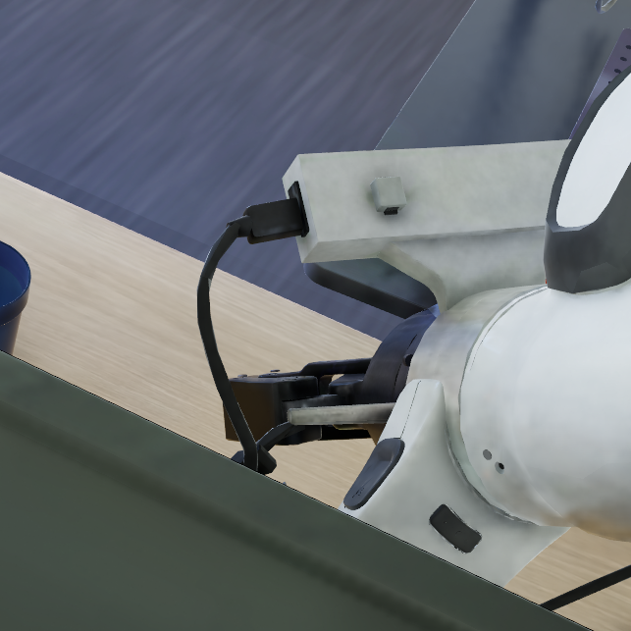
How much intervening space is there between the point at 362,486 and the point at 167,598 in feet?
0.839

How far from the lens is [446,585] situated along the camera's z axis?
0.306 m

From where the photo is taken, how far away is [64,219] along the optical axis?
1.159 metres

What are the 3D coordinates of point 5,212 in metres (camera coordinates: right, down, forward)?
(-0.227, -0.075, 1.152)

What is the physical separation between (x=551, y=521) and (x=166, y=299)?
0.595 meters

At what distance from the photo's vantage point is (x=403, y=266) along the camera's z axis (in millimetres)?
605

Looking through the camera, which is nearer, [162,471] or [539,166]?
[162,471]

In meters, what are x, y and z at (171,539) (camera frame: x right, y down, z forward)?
(-0.030, 0.046, 0.321)

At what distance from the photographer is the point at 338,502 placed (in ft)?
3.268

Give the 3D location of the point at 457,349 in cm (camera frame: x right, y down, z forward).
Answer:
(5.1, 1.2, 56.5)

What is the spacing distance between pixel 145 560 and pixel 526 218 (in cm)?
32.4

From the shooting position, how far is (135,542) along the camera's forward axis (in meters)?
0.324

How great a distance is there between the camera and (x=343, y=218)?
1.923ft

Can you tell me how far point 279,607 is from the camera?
1.039 ft

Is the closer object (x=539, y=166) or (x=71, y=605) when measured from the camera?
(x=71, y=605)

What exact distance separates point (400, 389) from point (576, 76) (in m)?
0.883

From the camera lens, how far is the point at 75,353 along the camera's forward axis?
1.054 m

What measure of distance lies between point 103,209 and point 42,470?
2151mm

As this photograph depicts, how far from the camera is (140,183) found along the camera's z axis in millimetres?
2521

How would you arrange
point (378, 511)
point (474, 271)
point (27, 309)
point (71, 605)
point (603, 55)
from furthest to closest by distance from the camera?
point (603, 55) → point (27, 309) → point (474, 271) → point (378, 511) → point (71, 605)

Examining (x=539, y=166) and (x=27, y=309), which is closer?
(x=539, y=166)

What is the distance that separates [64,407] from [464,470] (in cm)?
26.6

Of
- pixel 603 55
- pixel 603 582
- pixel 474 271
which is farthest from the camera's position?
pixel 603 55
